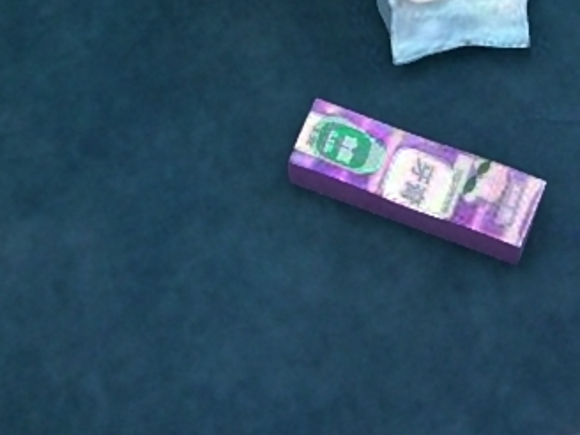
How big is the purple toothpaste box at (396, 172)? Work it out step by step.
True size ≈ 18.2 cm
Endpoints: (299, 137), (531, 223)
Apparent size = √((531 − 299)² + (223 − 137)²) = 247 px
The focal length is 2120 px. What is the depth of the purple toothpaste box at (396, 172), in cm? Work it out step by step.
Distance from the camera = focal length × true size / apparent size = 2120 × 18.2 / 247 = 156.2 cm
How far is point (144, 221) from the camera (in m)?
1.589
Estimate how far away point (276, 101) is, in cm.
161.3
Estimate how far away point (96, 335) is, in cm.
156.5
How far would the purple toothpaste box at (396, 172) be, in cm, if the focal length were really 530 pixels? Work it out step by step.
Distance from the camera = focal length × true size / apparent size = 530 × 18.2 / 247 = 39.1 cm
